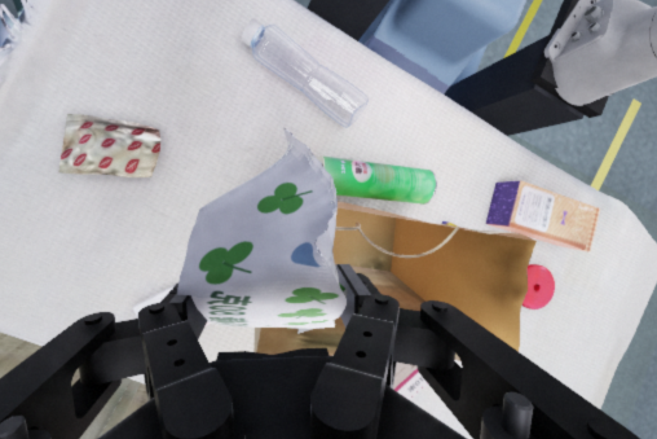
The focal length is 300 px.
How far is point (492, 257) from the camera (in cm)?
35.0
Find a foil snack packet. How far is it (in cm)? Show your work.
Position in the image: (120, 157)
Opposite edges: (63, 142), (159, 156)
Size in pixels = √((159 - 63)² + (156 - 142)²) = 97 px
Physical size ≈ 14.4 cm
Depth = focal length × physical size / size in pixels = 300 × 14.4 / 97 = 44.5 cm
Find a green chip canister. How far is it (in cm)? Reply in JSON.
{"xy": [408, 180], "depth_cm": 51.0}
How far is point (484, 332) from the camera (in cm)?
8.8
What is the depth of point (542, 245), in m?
0.636
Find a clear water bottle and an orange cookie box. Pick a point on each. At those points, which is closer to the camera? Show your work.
Clear water bottle: at (330, 99), depth ≈ 49.3 cm
Orange cookie box: at (545, 206), depth ≈ 56.9 cm
Depths: 49.3 < 56.9
Answer: clear water bottle
